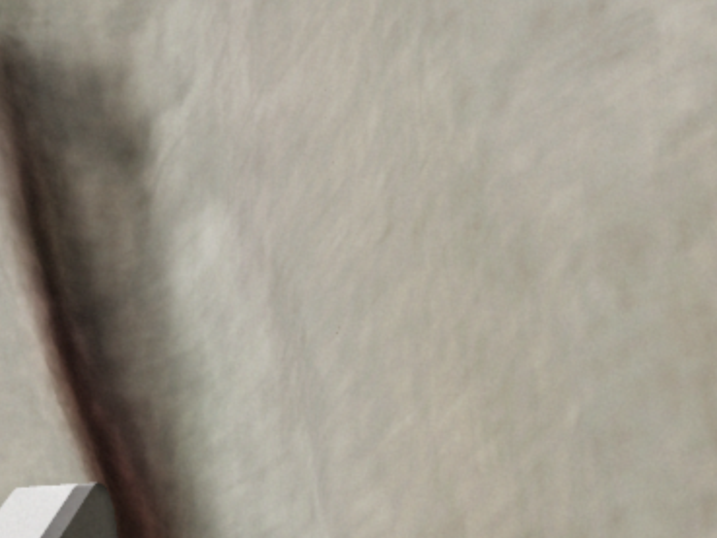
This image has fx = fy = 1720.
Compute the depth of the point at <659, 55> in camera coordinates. The depth is 6.1 in.
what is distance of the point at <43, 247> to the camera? Approximately 10.4 in.
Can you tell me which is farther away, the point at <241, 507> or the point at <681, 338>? The point at <241, 507>, I'd say.
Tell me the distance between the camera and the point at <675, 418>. Depth: 5.5 in.
